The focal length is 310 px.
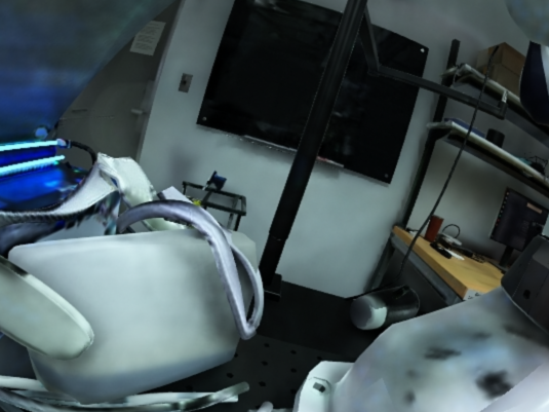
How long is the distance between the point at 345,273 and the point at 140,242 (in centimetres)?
196.5

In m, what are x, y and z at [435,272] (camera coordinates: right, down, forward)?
(0.711, 0.286, 1.229)

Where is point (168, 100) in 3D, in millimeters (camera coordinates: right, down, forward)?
(-646, -659, 1782)

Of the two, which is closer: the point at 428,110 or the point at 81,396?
the point at 81,396

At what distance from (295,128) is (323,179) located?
0.35 meters

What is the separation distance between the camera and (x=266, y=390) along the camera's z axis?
203mm

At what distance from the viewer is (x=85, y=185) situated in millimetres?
233

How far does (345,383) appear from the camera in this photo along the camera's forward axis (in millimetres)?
155

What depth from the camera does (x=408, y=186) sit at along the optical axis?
1.86m

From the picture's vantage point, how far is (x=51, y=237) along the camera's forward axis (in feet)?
0.69

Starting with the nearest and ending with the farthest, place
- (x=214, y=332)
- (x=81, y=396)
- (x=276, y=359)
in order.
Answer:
(x=81, y=396) < (x=214, y=332) < (x=276, y=359)

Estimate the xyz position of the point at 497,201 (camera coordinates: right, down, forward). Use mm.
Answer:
(1603, -46, 1858)

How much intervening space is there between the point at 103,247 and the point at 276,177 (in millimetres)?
1747

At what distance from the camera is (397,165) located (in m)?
1.83

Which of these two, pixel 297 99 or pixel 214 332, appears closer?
pixel 214 332

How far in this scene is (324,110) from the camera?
1.081 ft

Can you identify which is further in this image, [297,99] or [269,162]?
[269,162]

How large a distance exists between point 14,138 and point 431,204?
209.4 centimetres

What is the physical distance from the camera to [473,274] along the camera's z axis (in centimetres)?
121.3

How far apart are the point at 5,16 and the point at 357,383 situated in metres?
0.29

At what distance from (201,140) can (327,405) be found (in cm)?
181.9

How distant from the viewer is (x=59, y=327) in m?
0.10

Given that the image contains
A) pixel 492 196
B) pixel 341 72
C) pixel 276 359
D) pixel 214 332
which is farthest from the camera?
pixel 492 196
